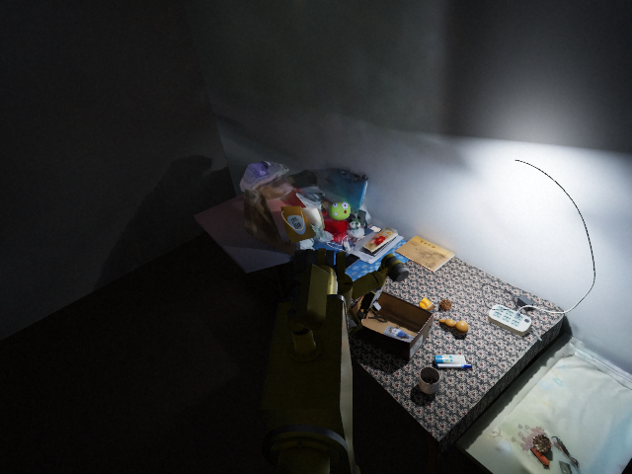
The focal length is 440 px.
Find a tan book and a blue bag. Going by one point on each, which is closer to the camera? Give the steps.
Tan book: at (417, 244), depth ≈ 236.7 cm
Blue bag: at (336, 186), depth ≈ 275.5 cm
Comparison: 236.7 < 275.5
Closer: tan book
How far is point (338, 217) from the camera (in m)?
2.587
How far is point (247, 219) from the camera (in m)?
2.551
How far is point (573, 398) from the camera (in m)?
1.706
